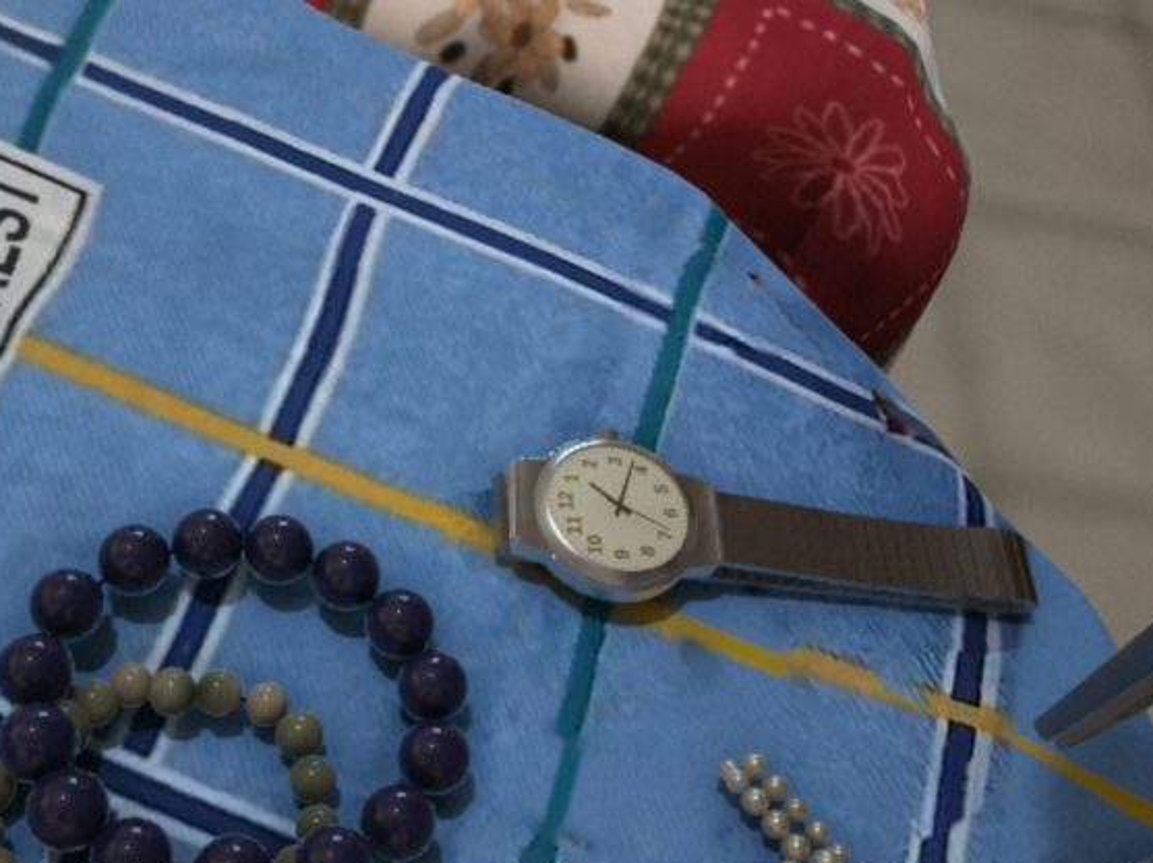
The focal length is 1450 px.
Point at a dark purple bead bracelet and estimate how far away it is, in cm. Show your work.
Pixel: (75, 613)
Edge pixels: (6, 700), (465, 700)
Size in pixels = 465 - 6 = 459 px
Real size ≈ 8.6 cm
Distance = focal length · real size / size in pixels = 1450 · 8.6 / 459 = 27.2 cm
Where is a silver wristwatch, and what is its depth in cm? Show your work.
Pixel: (582, 512)
Edge pixels: (492, 484), (990, 612)
Size in pixels = √((990 - 492)² + (612 - 484)²) = 514 px
Real size ≈ 11.8 cm
Distance = focal length · real size / size in pixels = 1450 · 11.8 / 514 = 33.3 cm
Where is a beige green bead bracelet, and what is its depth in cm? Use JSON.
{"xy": [98, 704], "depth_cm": 26.7}
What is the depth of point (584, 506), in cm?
31.0
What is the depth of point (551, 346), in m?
0.350
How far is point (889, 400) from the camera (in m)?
0.362
